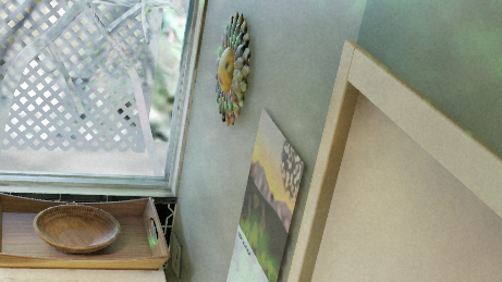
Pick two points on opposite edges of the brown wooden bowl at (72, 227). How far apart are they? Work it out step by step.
Actual size ≈ 25.2 cm
Edges: (34, 228), (119, 228)
Apparent size = 119 - 34 = 85 px
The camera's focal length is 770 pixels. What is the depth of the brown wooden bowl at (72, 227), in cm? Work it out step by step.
Distance = focal length * actual size / apparent size = 770 * 25.2 / 85 = 228.3 cm
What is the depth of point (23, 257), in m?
2.133
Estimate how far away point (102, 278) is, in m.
2.186
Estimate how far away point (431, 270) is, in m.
1.117
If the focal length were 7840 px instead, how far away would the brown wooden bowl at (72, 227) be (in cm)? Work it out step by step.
Distance = focal length * actual size / apparent size = 7840 * 25.2 / 85 = 2324.3 cm
